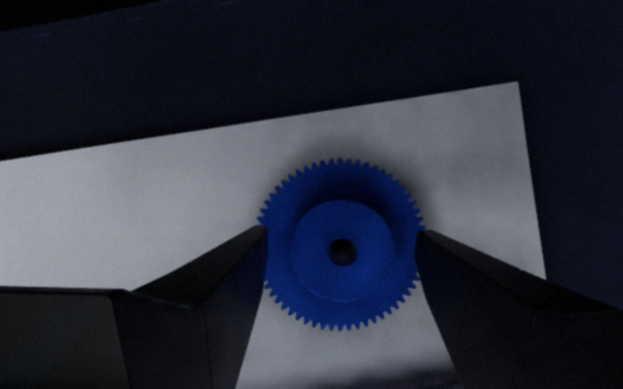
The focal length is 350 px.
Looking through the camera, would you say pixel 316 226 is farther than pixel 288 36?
No

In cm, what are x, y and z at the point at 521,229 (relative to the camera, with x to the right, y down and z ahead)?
(8.1, 1.3, 13.3)

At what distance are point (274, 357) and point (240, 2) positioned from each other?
14.0 cm

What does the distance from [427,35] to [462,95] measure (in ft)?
0.095

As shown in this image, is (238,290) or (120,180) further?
(120,180)

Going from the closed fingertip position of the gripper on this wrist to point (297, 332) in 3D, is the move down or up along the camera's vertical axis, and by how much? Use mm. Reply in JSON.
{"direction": "down", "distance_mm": 37}

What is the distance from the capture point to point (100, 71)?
0.453ft

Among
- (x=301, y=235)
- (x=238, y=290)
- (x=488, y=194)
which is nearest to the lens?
(x=238, y=290)

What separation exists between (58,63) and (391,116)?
0.134m

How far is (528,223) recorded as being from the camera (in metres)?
0.133

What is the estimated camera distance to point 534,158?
13.9 cm

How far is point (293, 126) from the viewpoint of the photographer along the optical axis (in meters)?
0.132

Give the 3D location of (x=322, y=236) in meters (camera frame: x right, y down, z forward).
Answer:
(0.004, 0.014, 0.112)

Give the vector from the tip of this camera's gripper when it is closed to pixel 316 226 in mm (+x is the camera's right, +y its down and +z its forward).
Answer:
(-8, -6, 1)

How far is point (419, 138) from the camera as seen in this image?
13.2cm

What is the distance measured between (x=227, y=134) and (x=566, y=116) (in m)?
0.135

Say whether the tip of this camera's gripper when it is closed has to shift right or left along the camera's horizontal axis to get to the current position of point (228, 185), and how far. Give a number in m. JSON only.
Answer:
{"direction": "left", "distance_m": 0.042}

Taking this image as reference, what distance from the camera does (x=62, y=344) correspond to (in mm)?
38

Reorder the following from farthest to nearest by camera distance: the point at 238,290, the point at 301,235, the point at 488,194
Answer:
the point at 488,194, the point at 301,235, the point at 238,290

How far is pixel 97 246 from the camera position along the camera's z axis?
132mm

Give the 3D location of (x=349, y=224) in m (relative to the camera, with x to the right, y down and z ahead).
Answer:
(0.013, 0.010, 0.112)

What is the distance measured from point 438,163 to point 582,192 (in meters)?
0.062

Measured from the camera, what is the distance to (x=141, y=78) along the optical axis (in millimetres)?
138

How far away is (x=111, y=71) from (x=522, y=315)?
0.516 ft

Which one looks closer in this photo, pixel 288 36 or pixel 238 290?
pixel 238 290

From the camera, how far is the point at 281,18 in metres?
0.138

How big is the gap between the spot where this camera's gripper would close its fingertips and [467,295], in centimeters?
4.2
